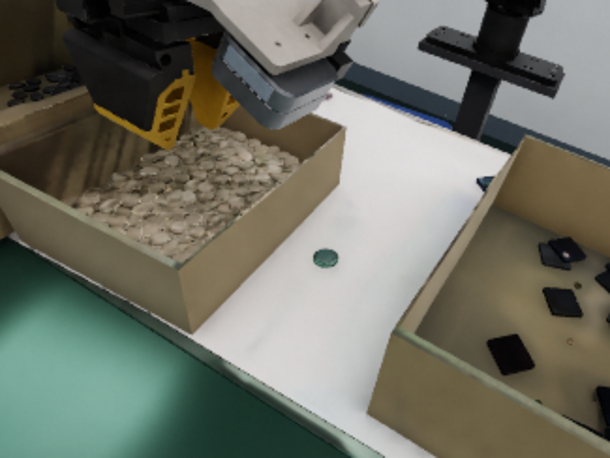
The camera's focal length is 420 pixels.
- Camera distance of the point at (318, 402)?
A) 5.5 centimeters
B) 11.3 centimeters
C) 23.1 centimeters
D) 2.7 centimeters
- C) 23.1 centimeters
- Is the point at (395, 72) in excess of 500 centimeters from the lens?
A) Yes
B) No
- B) No
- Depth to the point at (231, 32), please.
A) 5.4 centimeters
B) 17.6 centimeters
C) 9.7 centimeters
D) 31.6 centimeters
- B) 17.6 centimeters
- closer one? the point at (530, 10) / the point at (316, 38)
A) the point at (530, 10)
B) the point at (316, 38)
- B) the point at (316, 38)
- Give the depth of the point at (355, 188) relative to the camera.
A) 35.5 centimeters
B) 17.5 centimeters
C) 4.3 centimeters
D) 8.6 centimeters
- A) 35.5 centimeters
